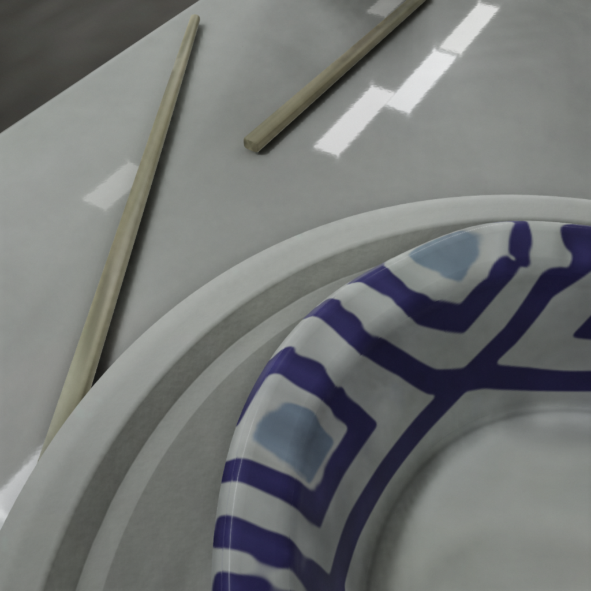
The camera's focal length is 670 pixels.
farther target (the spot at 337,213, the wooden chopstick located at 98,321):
the spot at 337,213
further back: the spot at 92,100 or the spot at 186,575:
the spot at 92,100
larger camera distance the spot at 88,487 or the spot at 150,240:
the spot at 150,240
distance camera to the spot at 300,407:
11.7 cm
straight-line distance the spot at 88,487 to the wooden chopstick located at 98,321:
5.7 cm
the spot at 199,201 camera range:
21.0 cm
